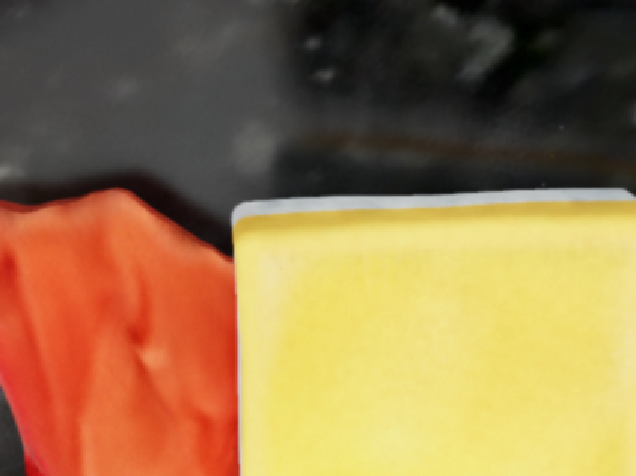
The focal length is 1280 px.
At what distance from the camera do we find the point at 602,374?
24.5 cm

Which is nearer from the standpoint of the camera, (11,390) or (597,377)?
(597,377)

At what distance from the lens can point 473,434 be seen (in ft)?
0.811

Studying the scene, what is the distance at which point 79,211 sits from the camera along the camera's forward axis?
0.261 m

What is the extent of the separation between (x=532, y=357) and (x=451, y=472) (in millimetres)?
27

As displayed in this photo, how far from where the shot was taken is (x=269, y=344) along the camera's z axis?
0.237m

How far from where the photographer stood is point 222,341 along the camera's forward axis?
264mm

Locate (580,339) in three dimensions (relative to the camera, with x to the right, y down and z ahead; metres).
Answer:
(0.049, 0.019, 0.243)

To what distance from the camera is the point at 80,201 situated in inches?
10.29

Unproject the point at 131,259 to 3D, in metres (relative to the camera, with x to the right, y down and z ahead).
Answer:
(-0.038, 0.005, 0.261)

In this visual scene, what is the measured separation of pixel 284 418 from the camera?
0.793ft

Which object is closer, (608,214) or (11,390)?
(608,214)

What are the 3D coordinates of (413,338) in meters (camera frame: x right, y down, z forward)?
(0.018, 0.018, 0.240)

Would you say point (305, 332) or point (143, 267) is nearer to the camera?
point (305, 332)

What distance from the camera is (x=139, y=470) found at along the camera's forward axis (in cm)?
26.2

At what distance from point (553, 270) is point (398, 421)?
41 millimetres

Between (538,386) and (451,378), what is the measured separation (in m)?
0.017

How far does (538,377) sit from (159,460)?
0.259ft

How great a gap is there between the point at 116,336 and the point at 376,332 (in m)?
0.059

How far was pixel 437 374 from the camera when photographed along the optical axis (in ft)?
0.795
